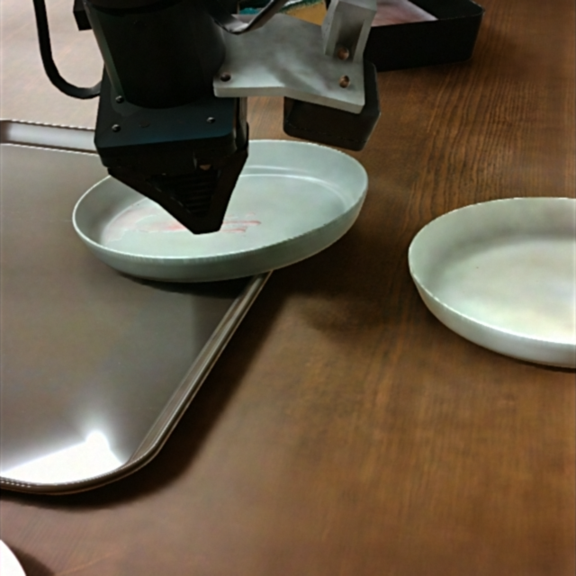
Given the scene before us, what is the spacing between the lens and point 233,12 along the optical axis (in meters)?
0.637

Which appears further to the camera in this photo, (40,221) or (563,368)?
(40,221)

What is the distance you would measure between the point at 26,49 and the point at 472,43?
0.397 metres

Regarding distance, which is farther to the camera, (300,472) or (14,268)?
(14,268)

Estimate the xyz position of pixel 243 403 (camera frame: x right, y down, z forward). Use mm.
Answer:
(-23, 59, 661)

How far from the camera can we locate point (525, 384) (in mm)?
678

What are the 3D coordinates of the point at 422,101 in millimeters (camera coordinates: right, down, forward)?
(109, -152, 1054)

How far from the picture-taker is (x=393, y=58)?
3.641 feet

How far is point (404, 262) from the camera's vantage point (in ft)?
2.629

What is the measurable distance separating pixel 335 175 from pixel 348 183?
0.018 meters

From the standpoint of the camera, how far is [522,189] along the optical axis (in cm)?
90.0

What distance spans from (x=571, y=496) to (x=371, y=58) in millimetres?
587

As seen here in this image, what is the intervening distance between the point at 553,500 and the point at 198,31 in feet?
0.873

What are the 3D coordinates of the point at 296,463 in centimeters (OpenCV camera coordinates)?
(0.4, 8.3, 61.7)

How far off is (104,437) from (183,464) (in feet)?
0.141

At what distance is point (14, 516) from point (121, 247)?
0.253m

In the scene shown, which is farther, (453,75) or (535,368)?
(453,75)

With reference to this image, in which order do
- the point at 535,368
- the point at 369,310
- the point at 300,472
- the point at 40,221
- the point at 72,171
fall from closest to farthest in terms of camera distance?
the point at 300,472
the point at 535,368
the point at 369,310
the point at 40,221
the point at 72,171

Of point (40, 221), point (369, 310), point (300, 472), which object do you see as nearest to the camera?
point (300, 472)

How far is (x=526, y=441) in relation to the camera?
2.077 feet

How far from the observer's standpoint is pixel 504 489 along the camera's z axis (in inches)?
23.60

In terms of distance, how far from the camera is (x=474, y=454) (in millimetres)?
624

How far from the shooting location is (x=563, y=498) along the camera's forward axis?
1.948 feet
